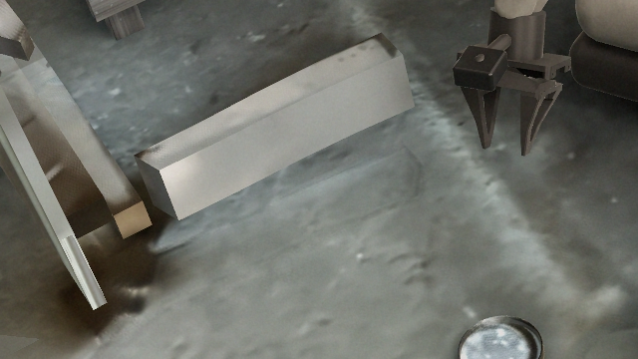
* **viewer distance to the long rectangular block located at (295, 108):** 1.96 meters
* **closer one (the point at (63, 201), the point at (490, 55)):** The point at (490, 55)
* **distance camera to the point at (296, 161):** 2.01 meters
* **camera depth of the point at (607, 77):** 1.97 meters
